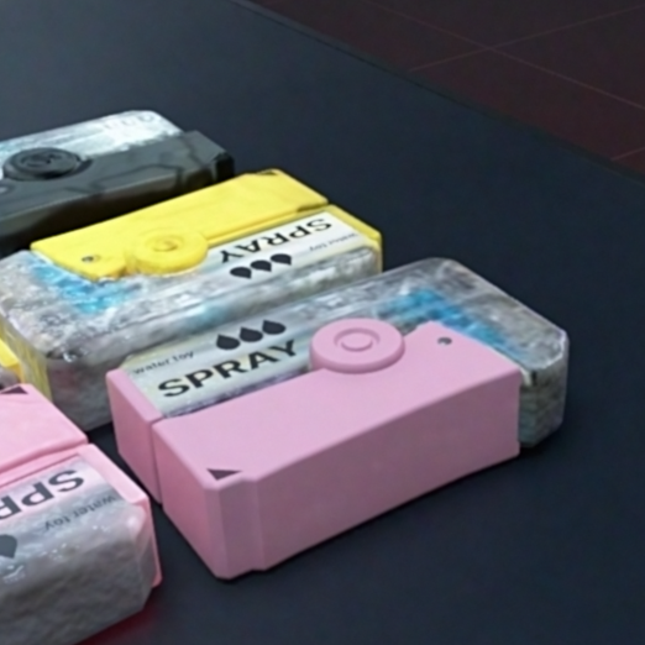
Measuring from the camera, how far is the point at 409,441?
257mm

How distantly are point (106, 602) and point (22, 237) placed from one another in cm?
14.2

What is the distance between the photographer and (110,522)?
0.23 metres

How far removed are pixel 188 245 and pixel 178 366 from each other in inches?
1.99

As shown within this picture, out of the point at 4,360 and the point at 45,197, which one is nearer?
the point at 4,360

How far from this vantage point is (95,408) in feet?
0.94

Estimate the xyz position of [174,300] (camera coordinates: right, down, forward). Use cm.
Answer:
(-3.4, -0.5, 29.8)

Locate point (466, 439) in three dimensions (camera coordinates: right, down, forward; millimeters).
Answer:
(30, 24, 266)

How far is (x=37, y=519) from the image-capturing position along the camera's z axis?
0.23 m

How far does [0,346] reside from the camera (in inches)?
11.17

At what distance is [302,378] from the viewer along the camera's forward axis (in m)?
0.27

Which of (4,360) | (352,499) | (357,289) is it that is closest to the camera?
(352,499)

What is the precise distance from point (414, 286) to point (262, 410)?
6.1 centimetres

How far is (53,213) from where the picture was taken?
347 mm

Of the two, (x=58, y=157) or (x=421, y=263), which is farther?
(x=58, y=157)

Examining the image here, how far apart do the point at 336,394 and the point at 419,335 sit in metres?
0.03

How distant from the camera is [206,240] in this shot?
0.33 meters

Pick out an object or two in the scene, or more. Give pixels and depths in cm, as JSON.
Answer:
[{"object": "pink grey block", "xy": [215, 413], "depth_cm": 25.5}]
